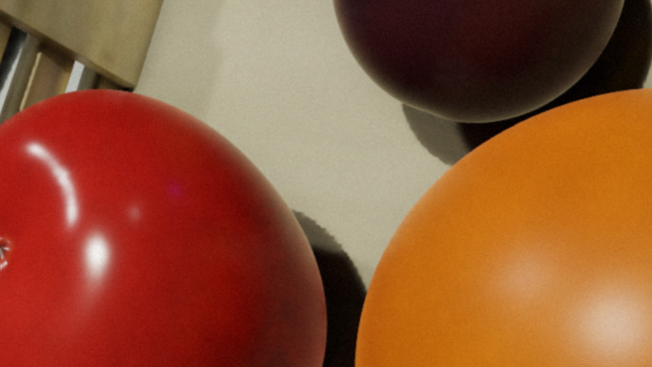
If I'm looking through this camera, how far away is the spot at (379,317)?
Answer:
The camera is 4.1 inches from the spot at (379,317).
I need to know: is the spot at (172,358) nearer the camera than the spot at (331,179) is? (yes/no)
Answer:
Yes.
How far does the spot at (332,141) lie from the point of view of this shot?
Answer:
The spot at (332,141) sits about 7.8 inches away.
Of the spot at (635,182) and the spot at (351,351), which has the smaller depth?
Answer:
Looks like the spot at (635,182).
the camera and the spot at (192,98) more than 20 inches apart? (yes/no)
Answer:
No.
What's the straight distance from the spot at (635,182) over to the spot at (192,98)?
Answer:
Approximately 6.1 inches.
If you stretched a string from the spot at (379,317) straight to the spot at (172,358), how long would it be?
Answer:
The distance is about 1.5 inches.
